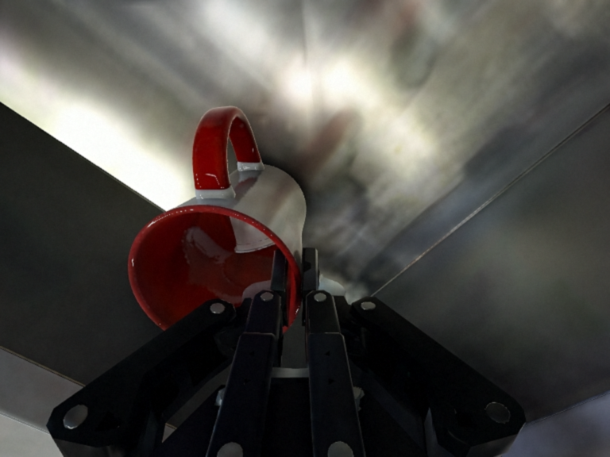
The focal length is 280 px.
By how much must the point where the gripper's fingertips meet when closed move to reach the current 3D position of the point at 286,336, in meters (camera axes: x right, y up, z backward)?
(-0.012, -0.075, -0.085)

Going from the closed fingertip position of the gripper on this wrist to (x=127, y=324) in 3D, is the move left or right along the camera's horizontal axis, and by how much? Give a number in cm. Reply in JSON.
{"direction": "left", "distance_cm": 10.3}

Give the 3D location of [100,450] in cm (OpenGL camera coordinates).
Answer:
(-5.1, -5.5, -7.0)

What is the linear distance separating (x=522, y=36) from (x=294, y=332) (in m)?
0.273

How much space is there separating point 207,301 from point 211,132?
0.080 metres

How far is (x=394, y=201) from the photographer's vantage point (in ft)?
0.781

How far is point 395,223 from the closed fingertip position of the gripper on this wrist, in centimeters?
12.1

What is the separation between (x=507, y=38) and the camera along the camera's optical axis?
7.14 inches

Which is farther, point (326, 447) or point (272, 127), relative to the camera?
point (272, 127)

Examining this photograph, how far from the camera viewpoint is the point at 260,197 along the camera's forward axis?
0.512 feet

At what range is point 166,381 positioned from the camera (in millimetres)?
104

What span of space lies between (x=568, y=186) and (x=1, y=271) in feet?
1.088

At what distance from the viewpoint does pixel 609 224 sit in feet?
0.478

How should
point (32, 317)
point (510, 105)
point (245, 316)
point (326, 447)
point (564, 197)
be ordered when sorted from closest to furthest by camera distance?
point (326, 447) → point (245, 316) → point (32, 317) → point (564, 197) → point (510, 105)

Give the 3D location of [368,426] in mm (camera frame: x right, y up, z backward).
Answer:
(18, -55, -79)

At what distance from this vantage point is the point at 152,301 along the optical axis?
0.508 ft

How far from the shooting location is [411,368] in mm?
94

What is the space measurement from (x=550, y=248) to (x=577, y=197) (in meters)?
0.037

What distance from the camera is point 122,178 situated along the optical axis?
0.809 feet

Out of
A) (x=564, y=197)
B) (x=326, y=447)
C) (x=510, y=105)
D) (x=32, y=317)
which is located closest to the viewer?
(x=326, y=447)

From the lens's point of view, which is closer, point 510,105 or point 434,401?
point 434,401

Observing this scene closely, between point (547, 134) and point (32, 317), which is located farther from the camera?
point (547, 134)

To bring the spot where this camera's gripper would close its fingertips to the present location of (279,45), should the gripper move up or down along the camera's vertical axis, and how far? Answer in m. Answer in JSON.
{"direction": "up", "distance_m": 0.147}

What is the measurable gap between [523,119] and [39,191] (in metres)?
0.340

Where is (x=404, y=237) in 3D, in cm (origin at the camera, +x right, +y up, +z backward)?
(8.9, -0.8, -25.1)

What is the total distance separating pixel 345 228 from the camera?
25.4 centimetres

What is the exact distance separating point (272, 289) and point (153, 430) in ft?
0.198
